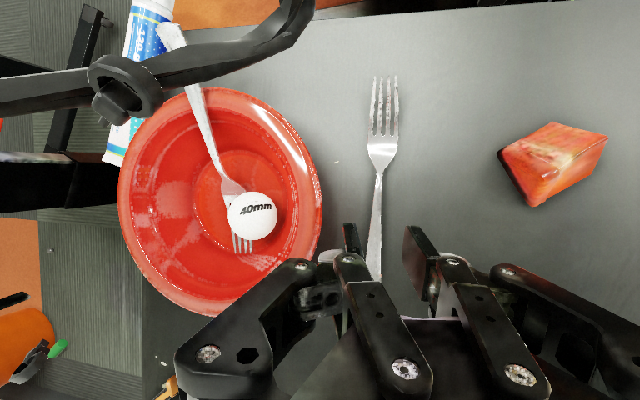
[request] If I'm looking through this camera, how far away is the white ball at (248, 217)?
[reply] 245 millimeters.
[request] Compare the red block at (527, 167) with the silver utensil at (377, 150): which one is closer to the camera?
[reply] The red block.
[request] Distance of the silver fork at (237, 189) from the lens?
[reply] 276 millimeters.
[request] Pixel (469, 164): more than 100 millimeters from the lens or not? Return a boolean.
[reply] True
[request] What distance separates pixel (457, 170) from the camera?
[reply] 249 millimeters.
[request] pixel (452, 46) further than 440 millimeters from cam
Return a boolean.
[reply] False
